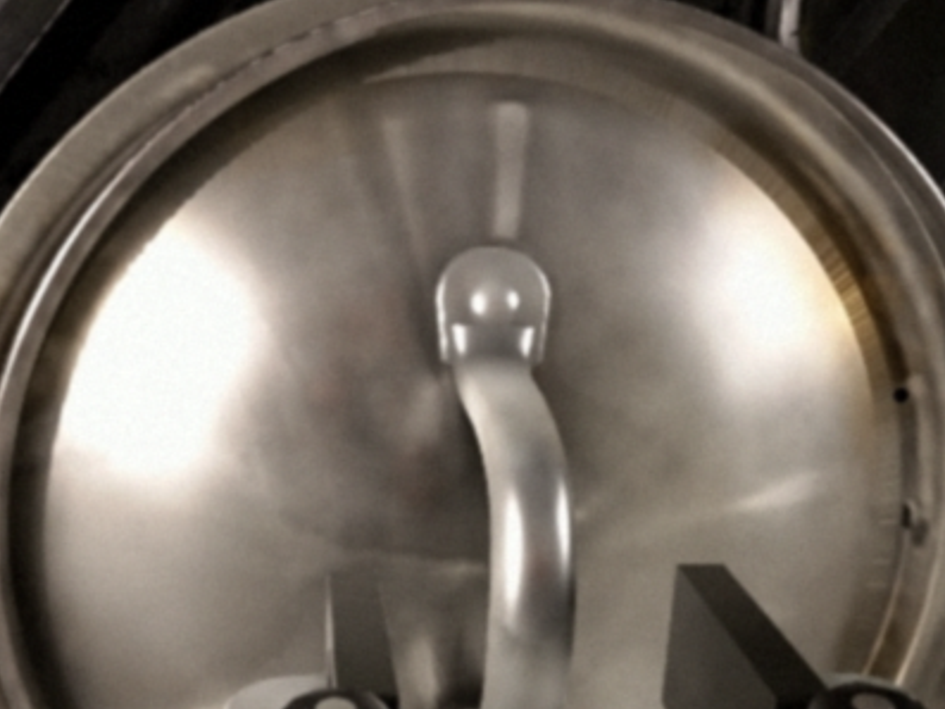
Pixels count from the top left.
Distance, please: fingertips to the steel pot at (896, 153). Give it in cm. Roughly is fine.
11 cm in a straight line.
